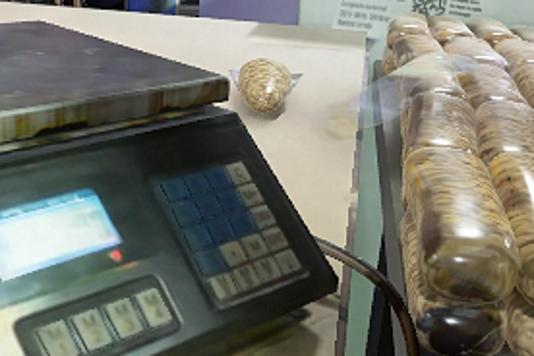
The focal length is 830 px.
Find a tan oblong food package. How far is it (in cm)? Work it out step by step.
Location: (461, 204)
Opposite edges: (418, 232), (506, 216)
Apparent size = √((506 − 418)² + (232 − 216)²) = 89 px
Real size ≈ 4.6 cm
Distance = focal length × real size ÷ apparent size = 830 × 4.6 ÷ 89 = 42.9 cm
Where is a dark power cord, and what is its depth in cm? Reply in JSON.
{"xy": [391, 295], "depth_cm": 38.8}
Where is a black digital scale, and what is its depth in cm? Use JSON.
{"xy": [51, 260], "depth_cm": 31.5}
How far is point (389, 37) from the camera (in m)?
0.93
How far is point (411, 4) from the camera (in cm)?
105.0
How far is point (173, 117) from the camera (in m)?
0.40
